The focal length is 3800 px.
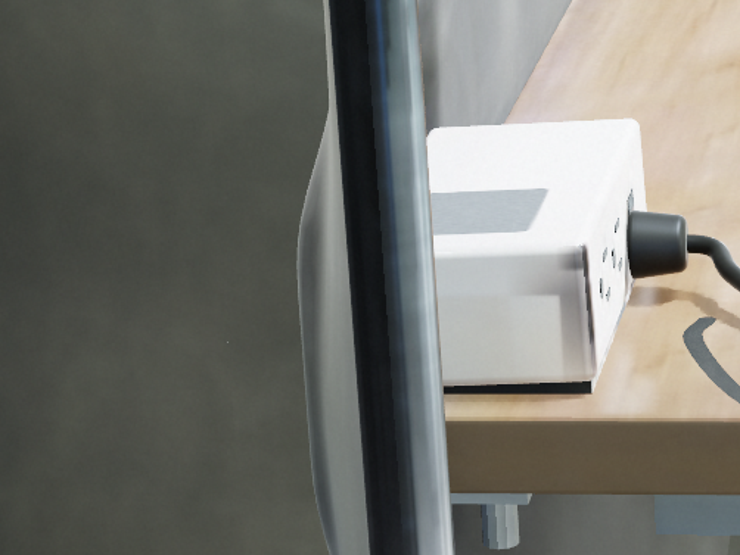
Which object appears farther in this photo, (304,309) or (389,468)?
(304,309)

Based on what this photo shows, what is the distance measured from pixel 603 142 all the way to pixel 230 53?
148.0 centimetres

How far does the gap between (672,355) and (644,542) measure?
2.239 ft

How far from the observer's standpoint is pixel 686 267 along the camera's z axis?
1208 mm

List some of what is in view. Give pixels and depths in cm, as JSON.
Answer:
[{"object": "white power outlet box", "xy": [580, 212], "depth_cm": 114.4}]

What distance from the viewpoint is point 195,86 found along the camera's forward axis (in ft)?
8.85

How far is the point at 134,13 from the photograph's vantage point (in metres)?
2.69

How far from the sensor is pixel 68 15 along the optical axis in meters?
2.70

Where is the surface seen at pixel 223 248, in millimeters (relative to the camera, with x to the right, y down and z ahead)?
(-105, -21, 2731)

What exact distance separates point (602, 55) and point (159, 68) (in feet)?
3.97

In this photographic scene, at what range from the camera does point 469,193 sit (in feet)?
3.86

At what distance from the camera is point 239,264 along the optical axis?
8.964 ft

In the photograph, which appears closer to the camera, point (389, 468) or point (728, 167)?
point (389, 468)

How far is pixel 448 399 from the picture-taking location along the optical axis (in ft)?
3.72

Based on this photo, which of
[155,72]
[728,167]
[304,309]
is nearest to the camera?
[304,309]

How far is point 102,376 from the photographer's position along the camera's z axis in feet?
9.12

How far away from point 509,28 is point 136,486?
4.653 ft

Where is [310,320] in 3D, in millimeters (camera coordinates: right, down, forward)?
(-17, 12, 1101)
